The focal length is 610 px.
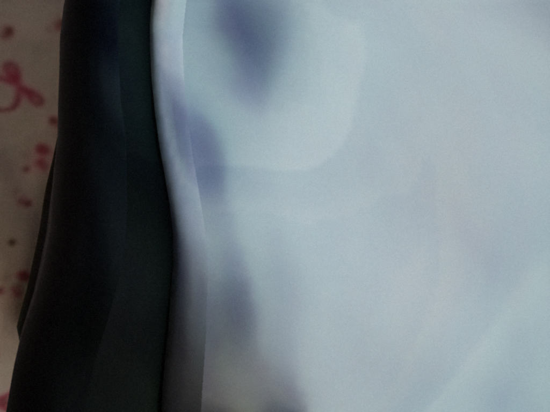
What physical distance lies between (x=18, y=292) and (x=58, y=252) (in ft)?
0.53

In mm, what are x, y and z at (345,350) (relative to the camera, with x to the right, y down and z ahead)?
(15, 30, 128)

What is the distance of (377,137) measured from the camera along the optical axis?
130 mm

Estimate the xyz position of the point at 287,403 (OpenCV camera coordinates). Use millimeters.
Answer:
(2, 40, 123)

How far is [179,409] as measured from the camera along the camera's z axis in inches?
4.74

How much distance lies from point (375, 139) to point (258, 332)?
1.86 inches

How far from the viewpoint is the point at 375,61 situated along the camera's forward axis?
12.8 centimetres

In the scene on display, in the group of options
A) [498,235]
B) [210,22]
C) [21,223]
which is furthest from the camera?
[21,223]

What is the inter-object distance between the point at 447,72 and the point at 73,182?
0.276ft

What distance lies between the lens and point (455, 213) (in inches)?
5.33

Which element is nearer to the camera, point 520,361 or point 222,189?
point 222,189

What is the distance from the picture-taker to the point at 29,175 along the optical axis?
0.892 ft

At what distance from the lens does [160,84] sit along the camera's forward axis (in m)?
0.12

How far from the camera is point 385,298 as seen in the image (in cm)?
13.1

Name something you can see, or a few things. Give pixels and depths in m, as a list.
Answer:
- folded black sweater [86, 358]: 0.118 m

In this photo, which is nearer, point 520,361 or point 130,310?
point 130,310

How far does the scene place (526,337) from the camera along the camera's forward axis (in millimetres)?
147
